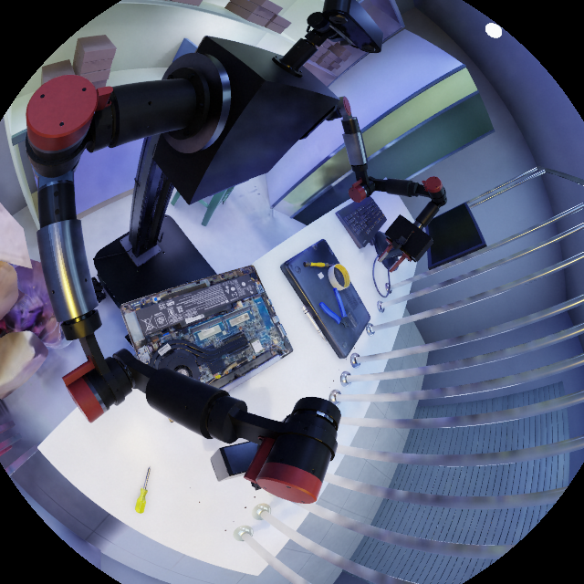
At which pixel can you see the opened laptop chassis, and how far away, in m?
[246, 331], 0.508 m

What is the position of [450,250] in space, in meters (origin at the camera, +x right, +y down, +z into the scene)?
(0.687, -0.180, 0.839)

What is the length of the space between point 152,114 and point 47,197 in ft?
0.522

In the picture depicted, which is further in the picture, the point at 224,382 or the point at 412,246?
the point at 412,246

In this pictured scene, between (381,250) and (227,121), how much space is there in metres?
0.953

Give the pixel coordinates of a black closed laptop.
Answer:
(341,339)

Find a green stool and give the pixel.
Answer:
(213,204)

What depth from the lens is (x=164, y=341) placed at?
0.390 meters

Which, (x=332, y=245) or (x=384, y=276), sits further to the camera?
(x=384, y=276)

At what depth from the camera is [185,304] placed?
1.431 feet

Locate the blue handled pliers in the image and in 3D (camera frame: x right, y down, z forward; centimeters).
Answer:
(341, 308), at (15.2, 5.2, 70.2)

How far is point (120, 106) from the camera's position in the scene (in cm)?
14.3

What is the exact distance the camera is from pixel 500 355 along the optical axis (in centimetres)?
33.1

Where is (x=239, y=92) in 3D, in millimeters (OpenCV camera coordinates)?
(-72, -275, 233)

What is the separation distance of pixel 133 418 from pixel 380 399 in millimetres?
536

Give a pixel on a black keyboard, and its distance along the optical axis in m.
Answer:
[358,225], 0.972 m

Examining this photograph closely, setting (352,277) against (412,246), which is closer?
(412,246)

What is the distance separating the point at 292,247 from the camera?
70.0 cm

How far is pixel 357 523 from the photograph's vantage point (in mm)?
240

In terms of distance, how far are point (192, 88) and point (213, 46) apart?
9.6 centimetres

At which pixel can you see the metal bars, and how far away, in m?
(362,527), 0.225 m

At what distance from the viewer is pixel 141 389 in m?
0.261

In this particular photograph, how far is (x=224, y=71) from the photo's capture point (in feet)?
0.639
